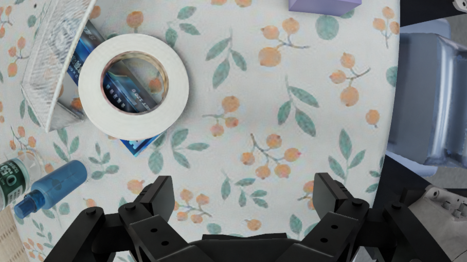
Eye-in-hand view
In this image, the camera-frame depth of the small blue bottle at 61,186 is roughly 28.7 centimetres.
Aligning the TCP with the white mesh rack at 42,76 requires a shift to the left.
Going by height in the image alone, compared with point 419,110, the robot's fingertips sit lower.
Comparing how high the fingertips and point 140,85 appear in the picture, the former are lower.
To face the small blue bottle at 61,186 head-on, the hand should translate 24.9 centimetres left and 6.6 centimetres down.
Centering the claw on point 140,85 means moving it 13.5 centimetres left and 5.7 centimetres up.
